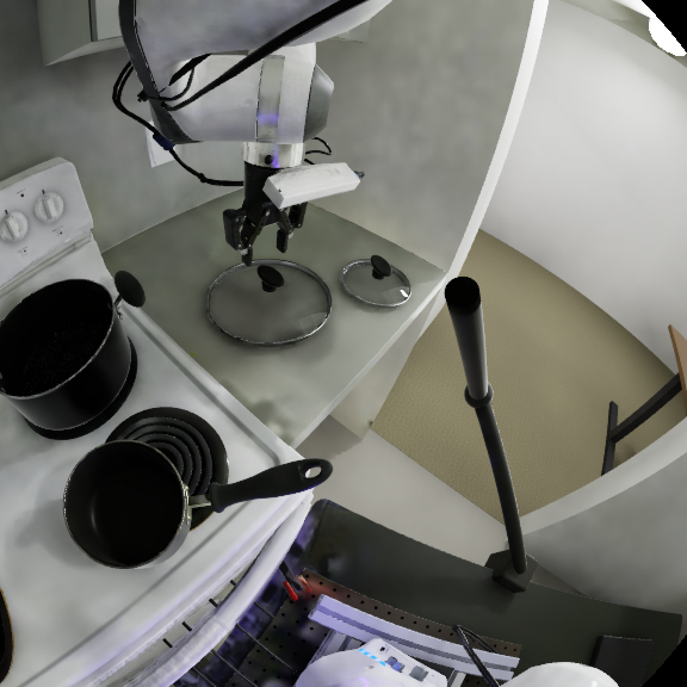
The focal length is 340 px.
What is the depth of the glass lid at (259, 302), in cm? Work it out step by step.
True size ~ 22.8 cm
Edges: (205, 302), (332, 302)
Size in the image = 332 - 205 = 127 px
Depth = focal length * true size / size in the image = 340 * 22.8 / 127 = 61.0 cm
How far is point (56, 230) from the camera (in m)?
0.468
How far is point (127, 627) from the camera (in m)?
0.257
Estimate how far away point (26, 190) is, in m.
0.396
